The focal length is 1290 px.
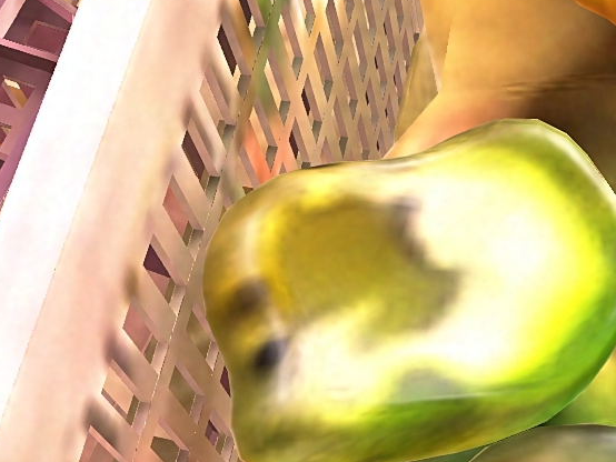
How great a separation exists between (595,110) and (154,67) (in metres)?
0.126

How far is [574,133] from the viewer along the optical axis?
1.150 feet

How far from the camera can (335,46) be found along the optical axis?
457 mm

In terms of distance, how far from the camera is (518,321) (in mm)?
302

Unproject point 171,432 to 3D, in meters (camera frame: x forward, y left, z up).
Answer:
(0.343, 0.036, -0.054)

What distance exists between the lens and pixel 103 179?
27.7 cm

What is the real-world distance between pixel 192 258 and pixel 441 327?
7.2 centimetres

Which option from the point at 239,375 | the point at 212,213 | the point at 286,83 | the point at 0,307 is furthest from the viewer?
the point at 286,83

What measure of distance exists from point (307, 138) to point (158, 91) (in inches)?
5.27

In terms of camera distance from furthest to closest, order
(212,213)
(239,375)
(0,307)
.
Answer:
(212,213) > (239,375) > (0,307)

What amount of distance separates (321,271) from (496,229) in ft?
0.140

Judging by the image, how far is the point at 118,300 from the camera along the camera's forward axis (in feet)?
0.963

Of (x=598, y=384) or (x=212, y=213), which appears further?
(x=212, y=213)

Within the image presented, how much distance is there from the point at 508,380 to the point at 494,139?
0.200 feet

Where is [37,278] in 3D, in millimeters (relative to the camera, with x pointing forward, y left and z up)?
(260, 55, -10)

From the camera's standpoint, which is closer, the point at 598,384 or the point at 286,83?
the point at 598,384

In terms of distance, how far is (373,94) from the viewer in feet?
1.700

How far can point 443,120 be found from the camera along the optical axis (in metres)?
0.372

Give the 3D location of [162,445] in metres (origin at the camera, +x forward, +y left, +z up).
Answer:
(0.361, 0.041, -0.061)

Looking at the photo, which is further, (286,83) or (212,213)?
(286,83)

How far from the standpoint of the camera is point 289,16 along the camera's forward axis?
0.391 meters

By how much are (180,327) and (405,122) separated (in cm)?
12.5

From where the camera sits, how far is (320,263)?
310 mm
